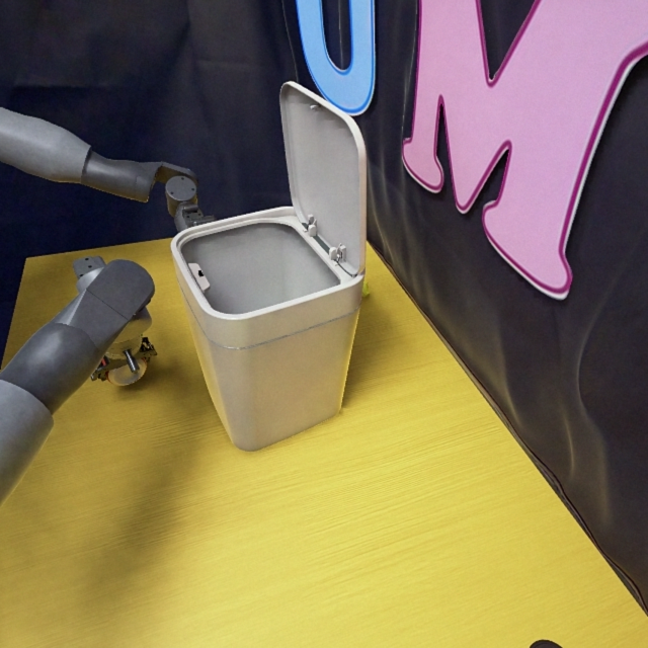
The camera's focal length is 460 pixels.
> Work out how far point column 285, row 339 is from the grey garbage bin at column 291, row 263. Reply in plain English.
Measured point to point, point column 285, row 339 and the grey garbage bin at column 291, row 263 are 23.9 cm apart.
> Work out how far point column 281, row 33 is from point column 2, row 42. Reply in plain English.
Measured point to point, point column 281, row 33 and point column 2, row 42 are 70.8 cm apart.
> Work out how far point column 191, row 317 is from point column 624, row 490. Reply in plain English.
Measured point to point, point column 191, row 317 and point column 624, row 490 are 56.5 cm apart.
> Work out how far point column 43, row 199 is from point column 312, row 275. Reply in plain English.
Measured point to point, point column 43, row 199 and point column 312, row 275 are 112.0 cm apart.
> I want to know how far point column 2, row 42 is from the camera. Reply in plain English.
Point column 2, row 42 is at a depth of 116.9 cm.
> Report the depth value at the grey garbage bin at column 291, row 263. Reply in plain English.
From the lens, the grey garbage bin at column 291, row 263 is about 78.5 cm away.
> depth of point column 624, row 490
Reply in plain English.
The camera sees point column 624, row 490 at a depth of 51.9 cm.
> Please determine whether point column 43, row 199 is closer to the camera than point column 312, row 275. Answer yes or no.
No
